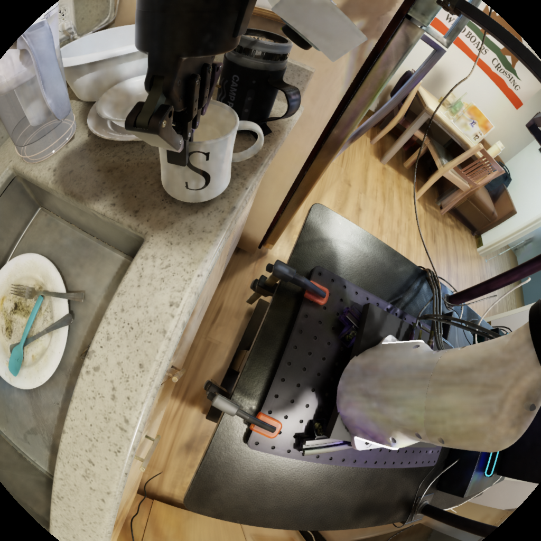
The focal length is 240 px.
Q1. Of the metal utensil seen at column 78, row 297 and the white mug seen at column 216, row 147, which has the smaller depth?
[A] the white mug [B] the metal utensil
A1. A

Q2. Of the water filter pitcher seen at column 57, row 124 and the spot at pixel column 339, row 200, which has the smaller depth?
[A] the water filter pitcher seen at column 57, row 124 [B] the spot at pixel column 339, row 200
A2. A

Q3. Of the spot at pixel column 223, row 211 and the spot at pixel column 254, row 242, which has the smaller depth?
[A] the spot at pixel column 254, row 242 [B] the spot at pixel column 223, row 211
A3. B

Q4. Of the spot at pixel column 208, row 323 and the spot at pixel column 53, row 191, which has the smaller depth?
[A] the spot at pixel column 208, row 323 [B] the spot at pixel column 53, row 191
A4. B

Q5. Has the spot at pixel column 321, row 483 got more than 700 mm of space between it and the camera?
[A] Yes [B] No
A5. B

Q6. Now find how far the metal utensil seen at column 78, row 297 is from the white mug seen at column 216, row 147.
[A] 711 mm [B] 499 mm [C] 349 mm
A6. C

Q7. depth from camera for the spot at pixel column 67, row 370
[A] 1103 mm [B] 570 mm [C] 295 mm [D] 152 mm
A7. C

